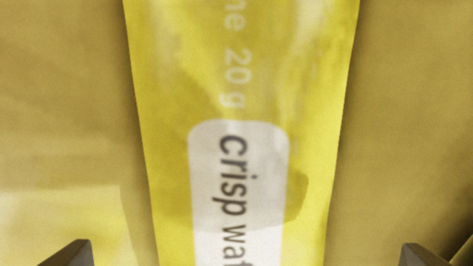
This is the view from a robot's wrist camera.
For alignment with pixel column 381, row 165, the direction of travel is right.
The off-center distance of pixel column 289, row 250 from the gripper centerline is 11 millimetres right.
The in-plane displacement between the gripper axis and pixel column 417, row 66 amounts to 38 millimetres right and 34 millimetres up.
Looking down the gripper's axis, the fingertips are behind pixel column 381, row 165 by 30 millimetres.
The distance between the lens and pixel column 289, row 250 is 136 millimetres.
For the fingertips to be even with pixel column 417, row 66, the arm must advance 25 millimetres.
